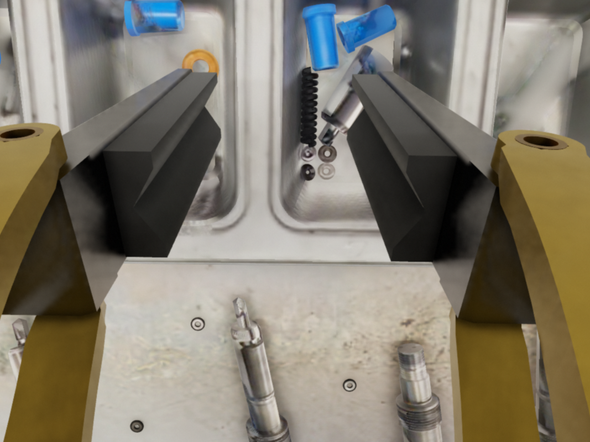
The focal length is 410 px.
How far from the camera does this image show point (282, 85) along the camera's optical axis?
151mm

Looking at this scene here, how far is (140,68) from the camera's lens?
0.181 meters

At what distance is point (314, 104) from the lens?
0.587ft

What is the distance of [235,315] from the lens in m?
0.203

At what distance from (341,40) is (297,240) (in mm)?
89

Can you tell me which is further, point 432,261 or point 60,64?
point 60,64

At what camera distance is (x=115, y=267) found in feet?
0.227

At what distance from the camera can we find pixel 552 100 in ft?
0.624

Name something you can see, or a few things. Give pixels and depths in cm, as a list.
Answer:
- copper washer (199, 52): 17.8 cm
- steel injector (242, 330): 20.0 cm
- black spring (306, 111): 17.9 cm
- blue plastic cap (318, 43): 16.9 cm

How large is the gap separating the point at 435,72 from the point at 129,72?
0.129 metres

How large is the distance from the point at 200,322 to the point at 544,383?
6.92 inches

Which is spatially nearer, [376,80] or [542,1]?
[376,80]

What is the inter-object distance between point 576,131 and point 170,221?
0.627 ft

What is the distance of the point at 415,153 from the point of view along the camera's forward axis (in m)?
0.065

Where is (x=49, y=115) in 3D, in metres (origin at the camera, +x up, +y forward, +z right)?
(0.039, 0.150, -0.090)

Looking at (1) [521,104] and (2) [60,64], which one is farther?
(1) [521,104]

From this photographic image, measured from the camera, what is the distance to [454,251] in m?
0.065

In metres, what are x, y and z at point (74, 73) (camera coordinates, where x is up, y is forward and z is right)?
(0.055, 0.152, -0.082)
